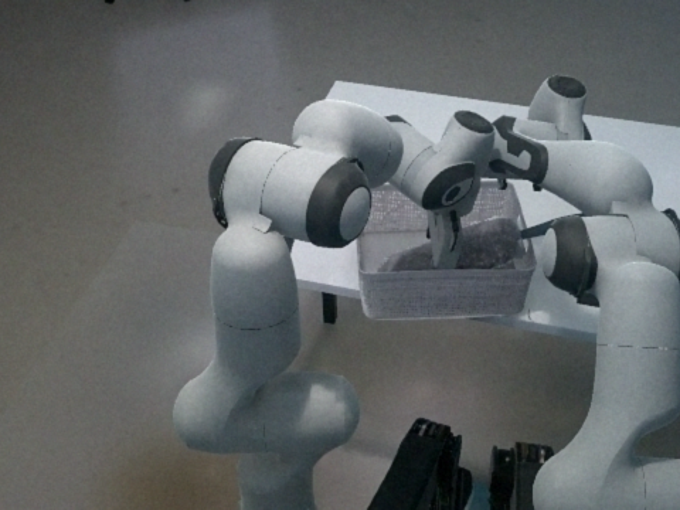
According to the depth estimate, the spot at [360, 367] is 9 feet from the camera.
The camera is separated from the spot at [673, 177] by 7 feet.
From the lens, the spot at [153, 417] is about 9 feet away.
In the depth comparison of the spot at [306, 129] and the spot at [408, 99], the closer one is the spot at [306, 129].
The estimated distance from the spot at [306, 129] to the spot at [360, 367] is 5 feet.
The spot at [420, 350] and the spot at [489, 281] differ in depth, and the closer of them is the spot at [489, 281].
